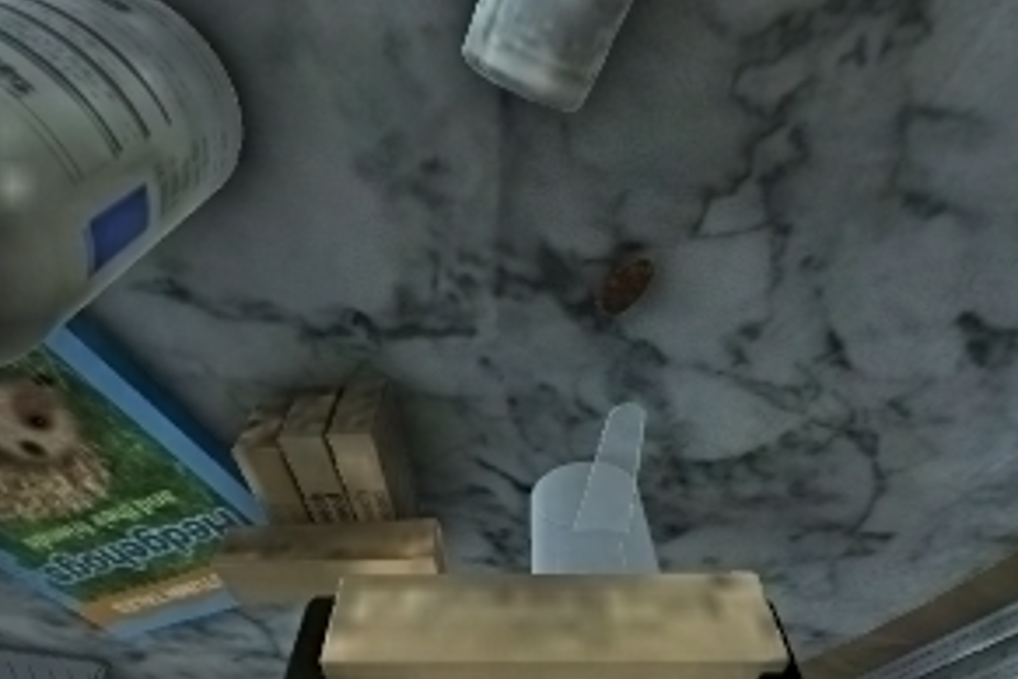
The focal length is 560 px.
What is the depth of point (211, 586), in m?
0.250
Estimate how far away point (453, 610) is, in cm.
9.5
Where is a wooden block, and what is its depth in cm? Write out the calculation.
Pixel: (680, 624)
Endpoints: (321, 649), (786, 649)
Span in the image = 786 − 321 = 465 px
Physical span ≈ 7.5 cm
Depth = focal length × physical span ÷ span in the image = 560 × 7.5 ÷ 465 = 9.0 cm
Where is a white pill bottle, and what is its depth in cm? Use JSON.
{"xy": [110, 131], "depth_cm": 9.3}
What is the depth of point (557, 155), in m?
0.147
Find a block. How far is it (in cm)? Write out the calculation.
Pixel: (313, 477)
Endpoints: (306, 385), (321, 523)
Span in the image = √((321 − 306)² + (523 − 385)²) = 139 px
Physical span ≈ 4.9 cm
Depth = focal length × physical span ÷ span in the image = 560 × 4.9 ÷ 139 = 19.7 cm
